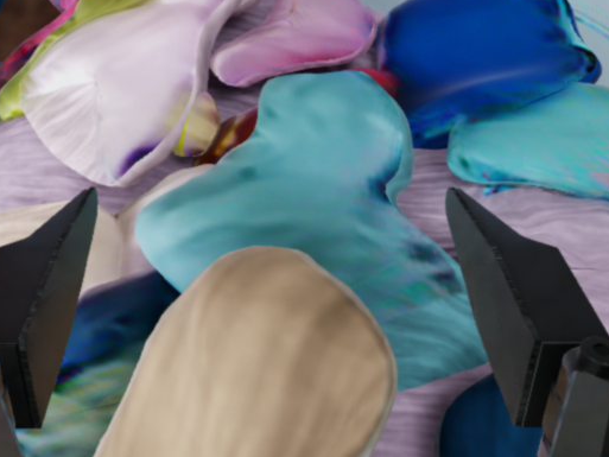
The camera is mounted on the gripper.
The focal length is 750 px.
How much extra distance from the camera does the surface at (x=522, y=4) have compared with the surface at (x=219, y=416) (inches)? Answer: 6.9
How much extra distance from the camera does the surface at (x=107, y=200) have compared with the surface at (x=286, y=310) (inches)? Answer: 4.9
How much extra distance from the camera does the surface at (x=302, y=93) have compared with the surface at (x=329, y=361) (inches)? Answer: 3.3
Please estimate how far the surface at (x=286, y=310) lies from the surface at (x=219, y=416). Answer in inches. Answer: 1.4
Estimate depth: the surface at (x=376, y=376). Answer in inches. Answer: 8.7
